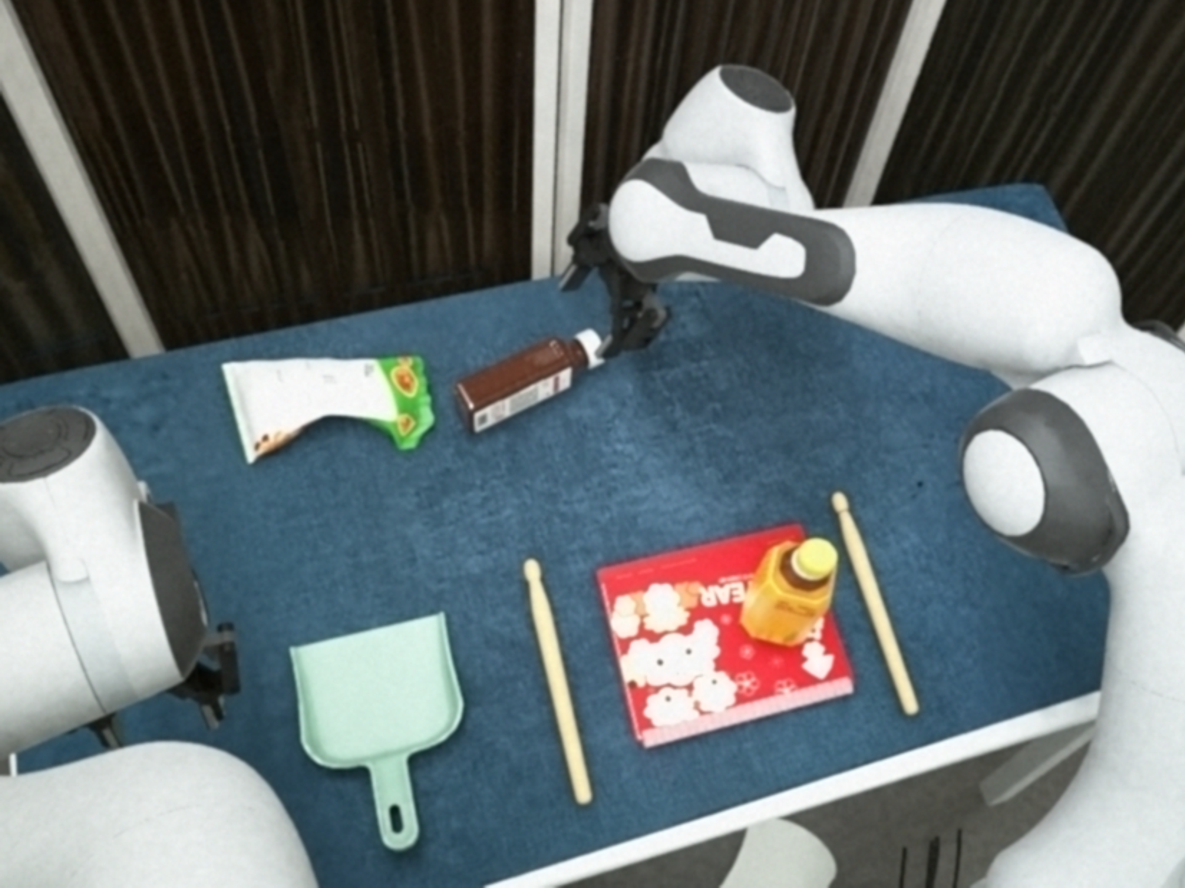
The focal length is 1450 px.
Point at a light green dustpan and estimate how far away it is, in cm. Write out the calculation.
Location: (347, 716)
Edge pixels: (363, 632), (409, 847)
Span in the image = sqrt((409 - 363)^2 + (847 - 632)^2) = 220 px
Actual span: about 21.1 cm
Distance from the camera = focal length * actual span / span in the image = 1450 * 21.1 / 220 = 139.1 cm
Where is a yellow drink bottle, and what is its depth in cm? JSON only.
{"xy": [789, 608], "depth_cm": 129.0}
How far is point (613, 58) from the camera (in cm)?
148.4
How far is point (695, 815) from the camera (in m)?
1.329
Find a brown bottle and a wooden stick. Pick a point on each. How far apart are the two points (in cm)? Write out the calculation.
Brown bottle: pixel (498, 388), depth: about 145.0 cm
Wooden stick: pixel (561, 715), depth: about 134.4 cm
Difference across the image: about 31.0 cm
Depth difference = 145.0 - 134.4 = 10.6 cm
Straight-line distance = sqrt(difference across the image^2 + depth difference^2) = sqrt(31.0^2 + 10.6^2) = 32.8 cm
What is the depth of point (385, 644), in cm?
136.7
